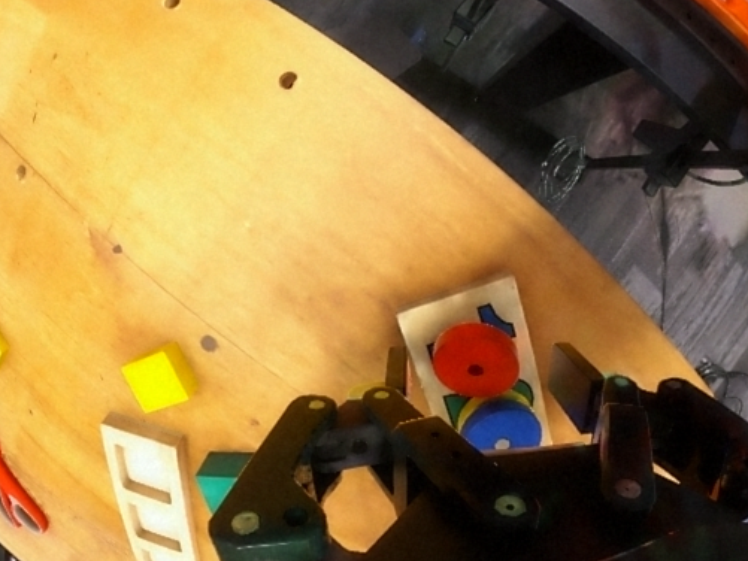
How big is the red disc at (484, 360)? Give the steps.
Real span: about 3.5 cm
Edges: (432, 360), (519, 360)
Span in pixels = 519 - 432 = 87 px
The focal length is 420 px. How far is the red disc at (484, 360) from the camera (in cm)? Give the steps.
Depth = focal length * real span / span in pixels = 420 * 3.5 / 87 = 16.9 cm
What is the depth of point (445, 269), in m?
0.18
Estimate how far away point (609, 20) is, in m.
0.22
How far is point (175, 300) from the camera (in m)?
0.19
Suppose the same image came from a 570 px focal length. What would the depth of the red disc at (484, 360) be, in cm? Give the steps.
Depth = focal length * real span / span in pixels = 570 * 3.5 / 87 = 22.9 cm
